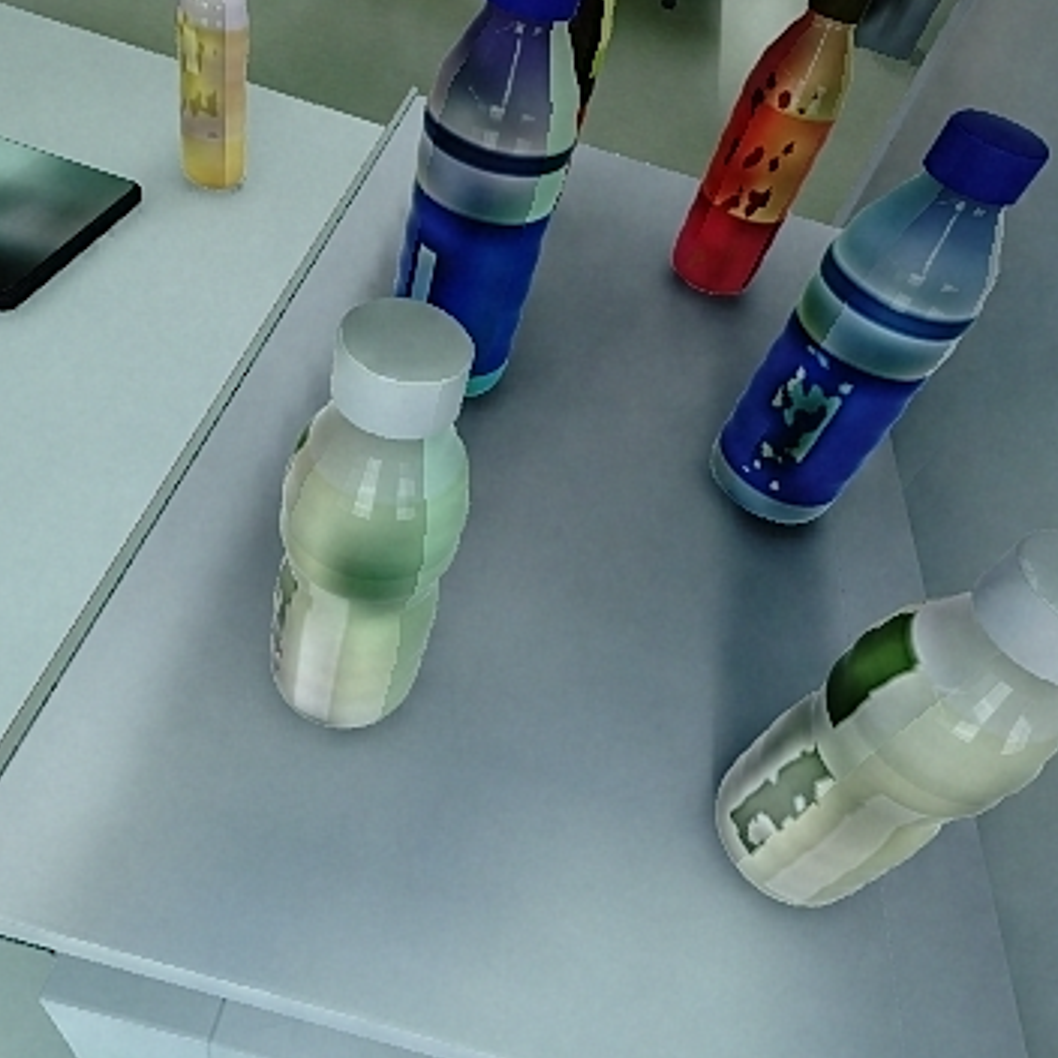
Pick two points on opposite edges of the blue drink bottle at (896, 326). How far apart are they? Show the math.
Physical span ≈ 7.1 cm
Edges: (818, 267), (943, 361)
Apparent span = √((943 - 818)² + (361 - 267)²) = 156 px
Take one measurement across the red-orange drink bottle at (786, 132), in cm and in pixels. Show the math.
Physical span ≈ 6.2 cm
Edges: (733, 106), (821, 150)
Apparent span = √((821 - 733)² + (150 - 106)²) = 98 px
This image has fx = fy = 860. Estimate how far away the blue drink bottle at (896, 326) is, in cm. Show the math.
Depth = focal length · physical span / apparent span = 860 · 7.1 / 156 = 39.1 cm
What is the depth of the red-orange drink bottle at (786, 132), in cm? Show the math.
Depth = focal length · physical span / apparent span = 860 · 6.2 / 98 = 54.4 cm
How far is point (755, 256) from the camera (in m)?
0.606
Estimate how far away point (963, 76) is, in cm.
60.2
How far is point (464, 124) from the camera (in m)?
0.380
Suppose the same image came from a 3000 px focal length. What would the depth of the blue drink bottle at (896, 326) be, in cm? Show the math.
Depth = focal length · physical span / apparent span = 3000 · 7.1 / 156 = 136.5 cm
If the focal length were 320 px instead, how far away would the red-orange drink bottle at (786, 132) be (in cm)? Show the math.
Depth = focal length · physical span / apparent span = 320 · 6.2 / 98 = 20.2 cm
